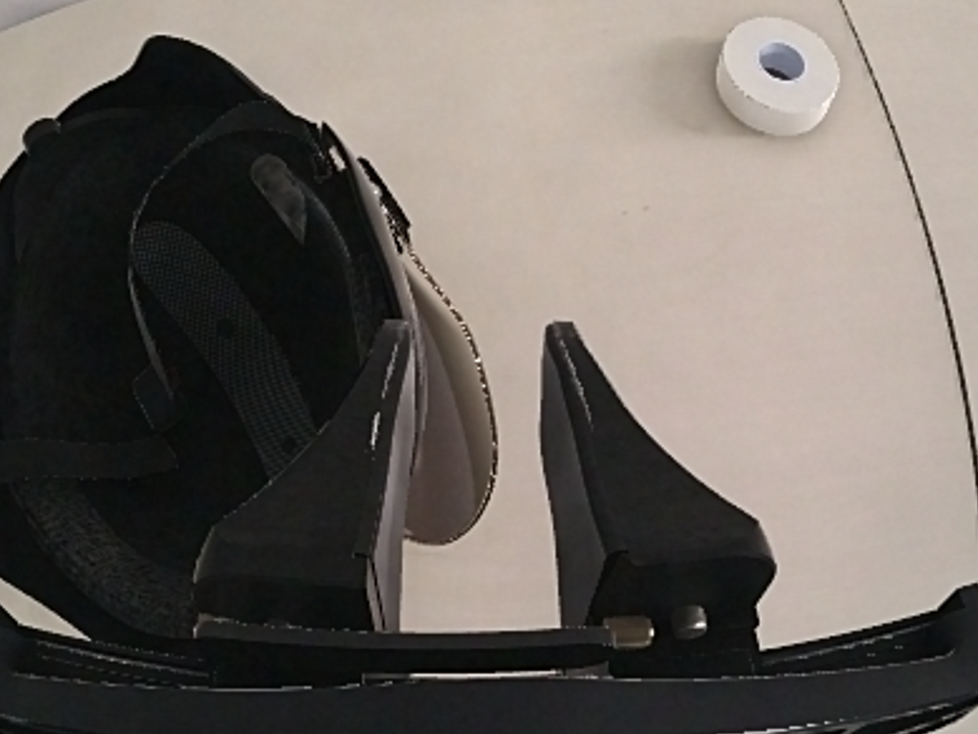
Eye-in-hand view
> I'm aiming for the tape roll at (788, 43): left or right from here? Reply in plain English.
For alignment with the tape roll, the direction of travel is right.
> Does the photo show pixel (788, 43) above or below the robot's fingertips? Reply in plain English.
Pixel (788, 43) appears above the robot's fingertips in the photo.
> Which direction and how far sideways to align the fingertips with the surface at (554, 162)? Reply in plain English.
With respect to the gripper tips, the lateral displacement of the surface at (554, 162) is 52 mm right.
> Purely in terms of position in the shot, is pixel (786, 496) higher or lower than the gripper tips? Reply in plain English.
Pixel (786, 496) is lower in the shot.
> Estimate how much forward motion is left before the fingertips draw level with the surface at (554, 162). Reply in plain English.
Moving straight along its axis, the tool tip reaches the level of the surface at (554, 162) after 244 mm.
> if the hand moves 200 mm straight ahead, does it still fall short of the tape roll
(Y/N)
Y
